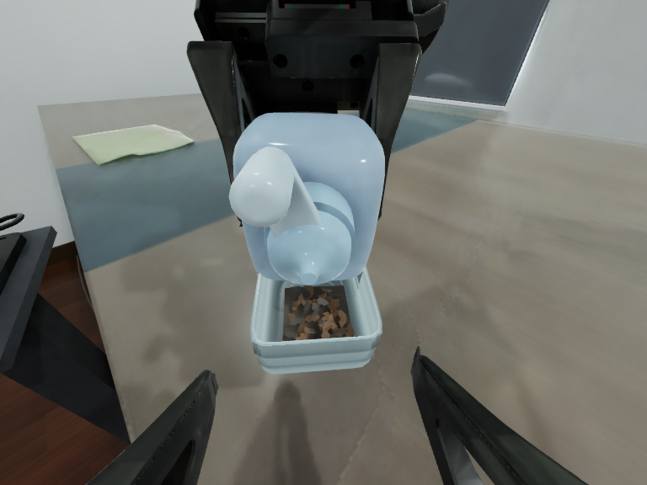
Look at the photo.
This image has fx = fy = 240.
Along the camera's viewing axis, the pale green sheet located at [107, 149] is 57.5 centimetres out.
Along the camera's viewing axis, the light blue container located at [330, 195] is 7.2 centimetres out.
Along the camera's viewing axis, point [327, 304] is 11.6 centimetres out.
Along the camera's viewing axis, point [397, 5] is 11.0 centimetres out.
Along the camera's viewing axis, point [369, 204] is 8.2 centimetres out.
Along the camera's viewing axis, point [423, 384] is 8.7 centimetres out.
